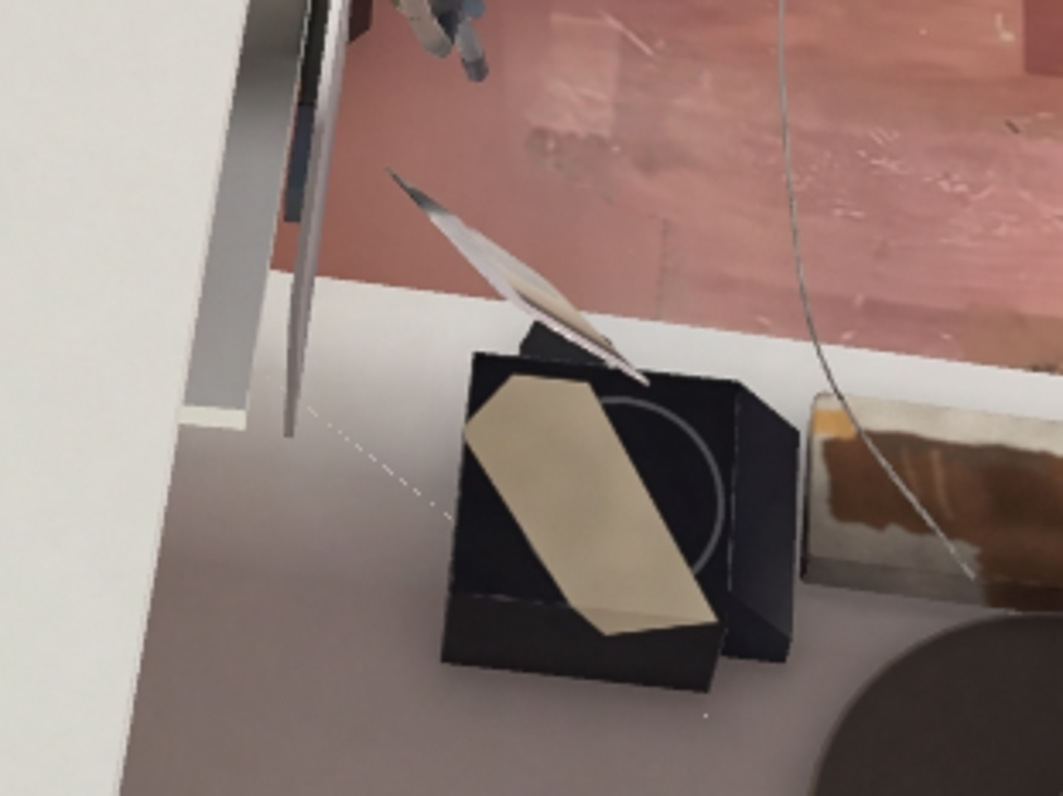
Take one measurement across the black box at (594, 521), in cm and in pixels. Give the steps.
Real size ≈ 17.1 cm
Endpoints: (454, 506), (796, 544)
Size in pixels = √((796 - 454)² + (544 - 506)²) = 344 px
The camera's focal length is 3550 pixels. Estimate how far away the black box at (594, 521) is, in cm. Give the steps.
Depth = focal length × real size / size in pixels = 3550 × 17.1 / 344 = 176.5 cm
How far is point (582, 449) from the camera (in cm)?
166.8
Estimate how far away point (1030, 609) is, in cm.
170.1
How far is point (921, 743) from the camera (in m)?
1.643
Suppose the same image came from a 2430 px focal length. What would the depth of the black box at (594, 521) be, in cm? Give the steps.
Depth = focal length × real size / size in pixels = 2430 × 17.1 / 344 = 120.8 cm
